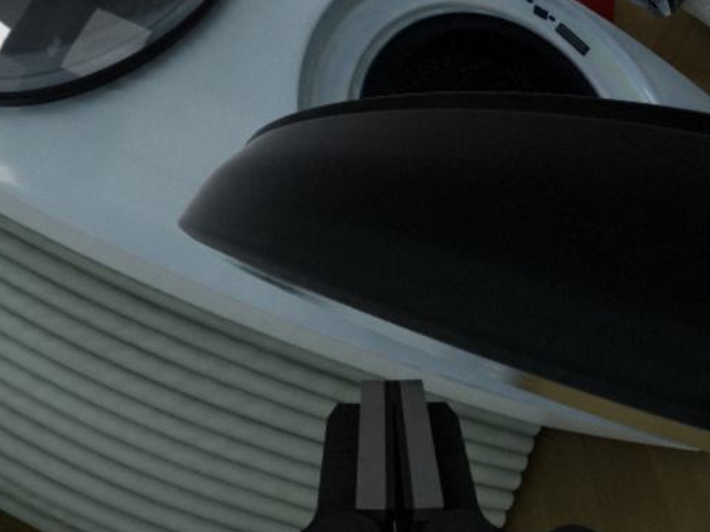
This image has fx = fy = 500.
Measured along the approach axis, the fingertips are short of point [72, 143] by 0.341 m.
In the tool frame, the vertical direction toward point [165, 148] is down.
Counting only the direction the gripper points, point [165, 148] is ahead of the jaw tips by 0.358 m.
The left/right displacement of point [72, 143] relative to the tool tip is 0.289 m left.
